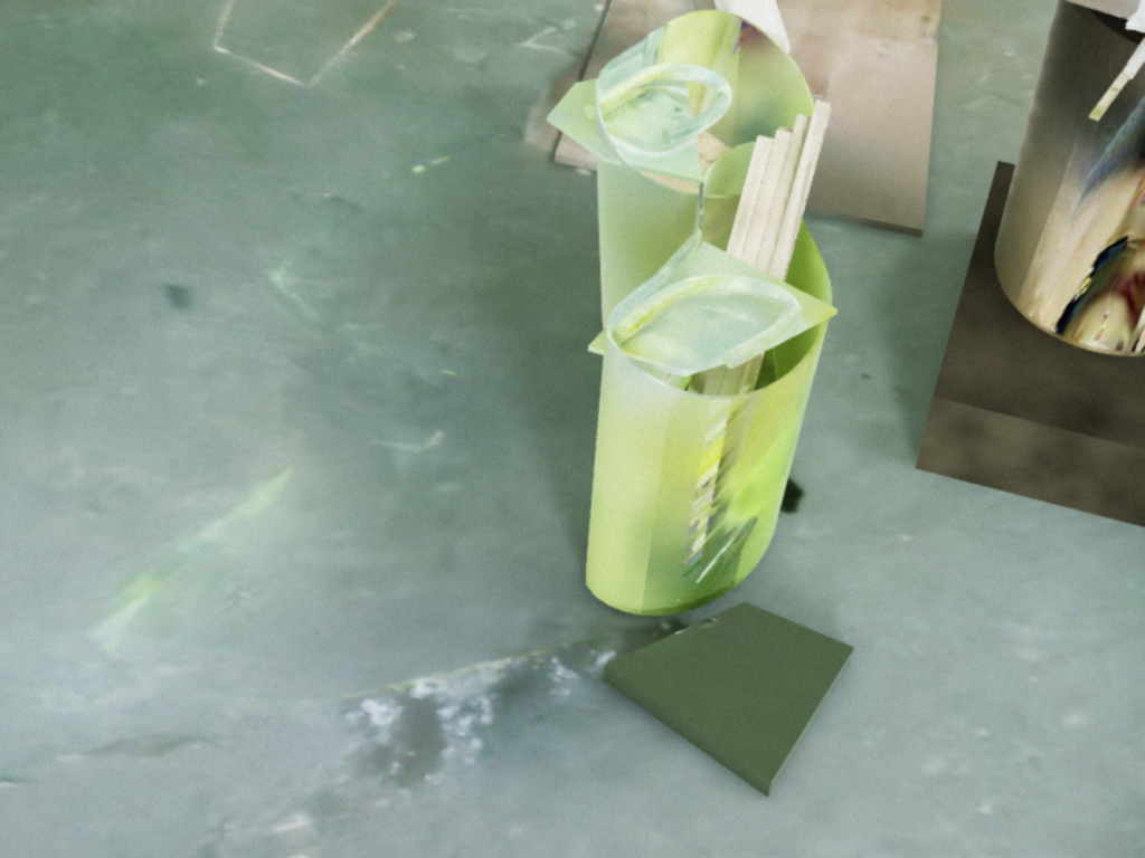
<question>I need the width of the dark board near x=768, y=660.</question>
<answer>approximately 0.5ft</answer>
<question>From the camera, how far is the dark board near x=768, y=660?</question>
<answer>approximately 7.6ft</answer>
